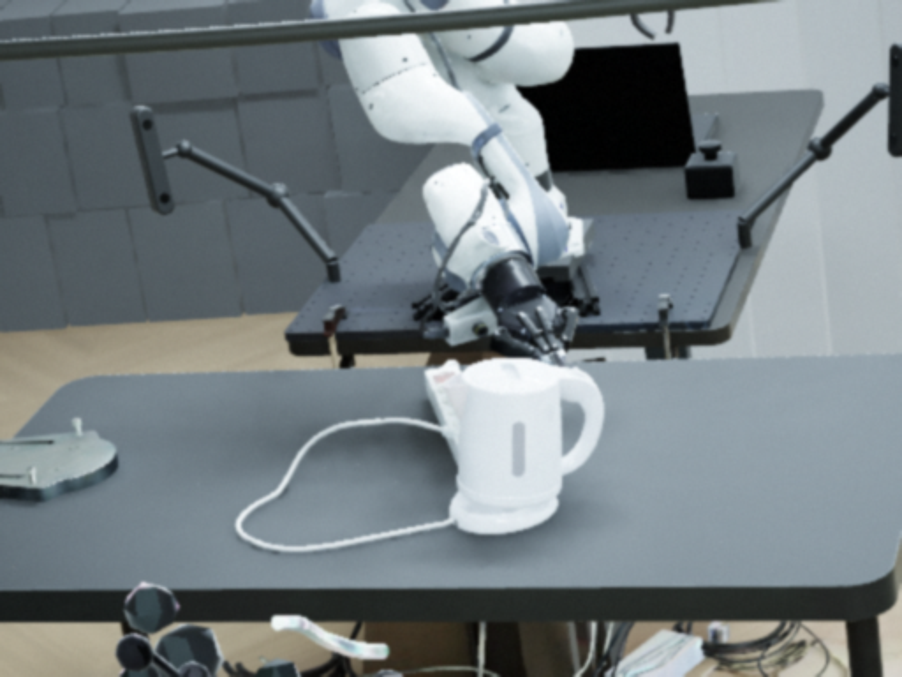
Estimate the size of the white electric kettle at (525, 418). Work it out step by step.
Physical span ~ 18.6 cm
Endpoints: (517, 358), (538, 504)
Span in the image = sqrt((538 - 517)**2 + (504 - 358)**2) = 148 px
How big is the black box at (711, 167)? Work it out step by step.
Physical span ~ 9.5 cm
Endpoints: (711, 141), (711, 199)
Span in the image = 199 - 141 = 58 px
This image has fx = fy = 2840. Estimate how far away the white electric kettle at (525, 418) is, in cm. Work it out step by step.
Distance = focal length * physical span / span in the image = 2840 * 18.6 / 148 = 356.9 cm
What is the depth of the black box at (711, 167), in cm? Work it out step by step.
Distance = focal length * physical span / span in the image = 2840 * 9.5 / 58 = 465.2 cm
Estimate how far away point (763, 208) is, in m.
4.41
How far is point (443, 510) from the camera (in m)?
3.64
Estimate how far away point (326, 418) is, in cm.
397.8
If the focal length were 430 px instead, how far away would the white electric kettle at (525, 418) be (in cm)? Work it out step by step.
Distance = focal length * physical span / span in the image = 430 * 18.6 / 148 = 54.0 cm
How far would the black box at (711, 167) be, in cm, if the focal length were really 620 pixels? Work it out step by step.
Distance = focal length * physical span / span in the image = 620 * 9.5 / 58 = 101.6 cm
